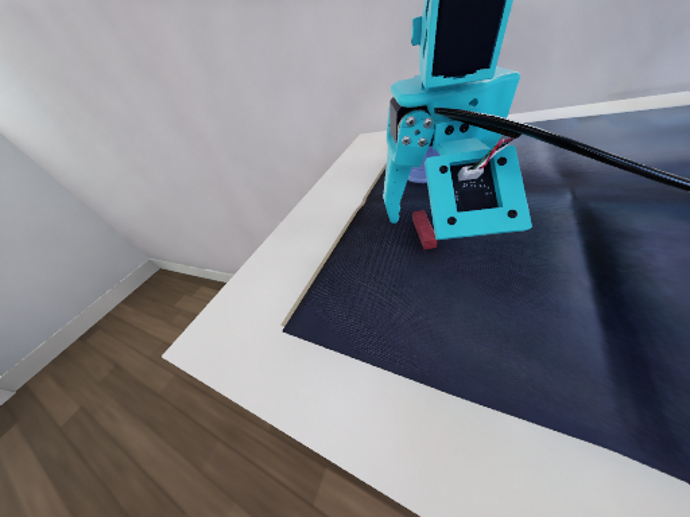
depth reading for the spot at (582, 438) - 4 inches.
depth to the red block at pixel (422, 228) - 8 inches.
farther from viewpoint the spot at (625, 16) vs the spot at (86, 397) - The spot at (86, 397).
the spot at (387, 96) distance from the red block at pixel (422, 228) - 13 inches.
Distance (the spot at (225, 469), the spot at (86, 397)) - 34 inches.
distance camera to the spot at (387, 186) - 7 inches.
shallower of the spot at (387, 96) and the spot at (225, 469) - The spot at (387, 96).
